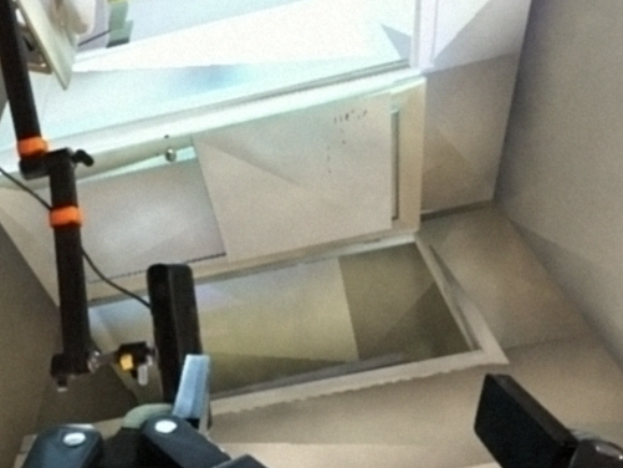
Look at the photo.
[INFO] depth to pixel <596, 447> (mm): 119
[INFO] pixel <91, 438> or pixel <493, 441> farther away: pixel <493, 441>
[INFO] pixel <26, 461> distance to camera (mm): 85
